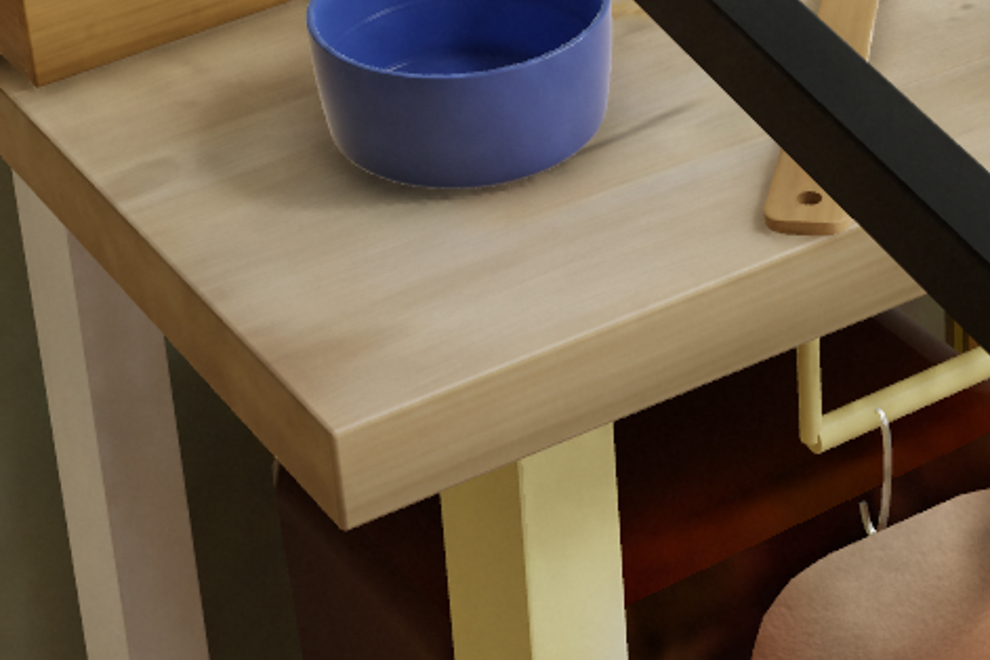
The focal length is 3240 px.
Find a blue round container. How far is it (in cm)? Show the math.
Pixel: (402, 22)
Endpoints: (311, 60), (611, 60)
Size in pixels = 611 − 311 = 300 px
Real size ≈ 10.4 cm
Depth = focal length × real size ÷ size in pixels = 3240 × 10.4 ÷ 300 = 112.3 cm
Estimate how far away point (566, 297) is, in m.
1.063
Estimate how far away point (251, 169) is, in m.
1.144
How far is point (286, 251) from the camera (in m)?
1.096
